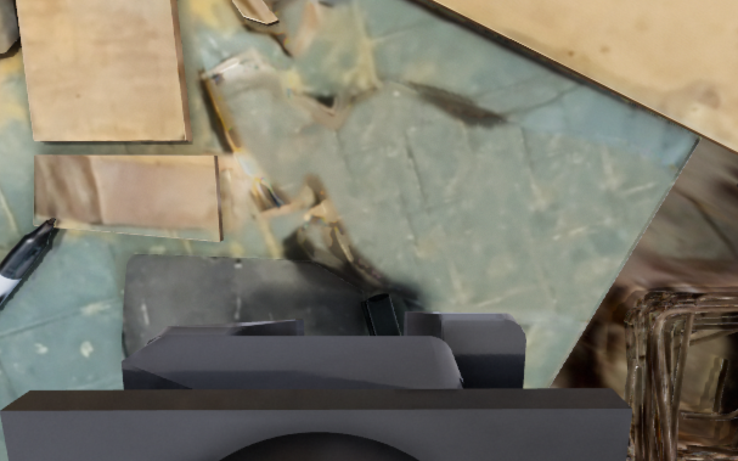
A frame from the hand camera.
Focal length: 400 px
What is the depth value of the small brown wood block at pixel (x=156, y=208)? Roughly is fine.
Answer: 22 centimetres.
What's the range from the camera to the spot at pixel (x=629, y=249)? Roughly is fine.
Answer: 22 centimetres.
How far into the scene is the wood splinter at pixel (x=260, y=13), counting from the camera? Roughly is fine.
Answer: 21 centimetres.
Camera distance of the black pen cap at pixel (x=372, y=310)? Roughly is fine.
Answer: 22 centimetres.
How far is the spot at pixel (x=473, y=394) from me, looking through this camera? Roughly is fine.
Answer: 7 centimetres.
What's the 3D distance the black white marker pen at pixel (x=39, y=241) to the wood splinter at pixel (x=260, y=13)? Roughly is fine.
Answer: 17 centimetres.
